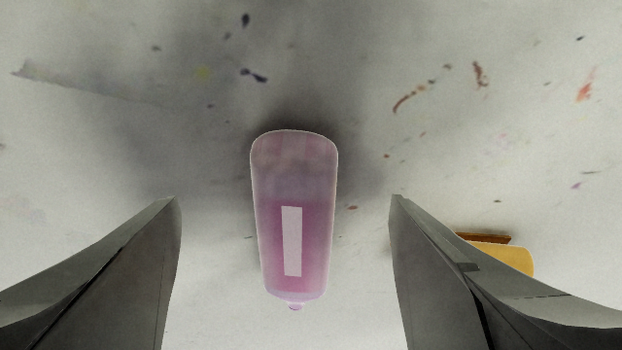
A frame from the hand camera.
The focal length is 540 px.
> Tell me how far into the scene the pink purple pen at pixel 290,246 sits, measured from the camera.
I'd say 16.3 cm.
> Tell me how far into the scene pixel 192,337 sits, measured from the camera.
I'd say 27.4 cm.
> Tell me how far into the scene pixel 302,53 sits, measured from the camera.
I'd say 12.1 cm.
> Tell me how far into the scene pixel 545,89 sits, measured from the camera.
I'd say 13.1 cm.
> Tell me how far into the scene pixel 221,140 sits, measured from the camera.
I'd say 14.6 cm.
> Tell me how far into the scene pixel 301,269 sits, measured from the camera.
I'd say 17.5 cm.
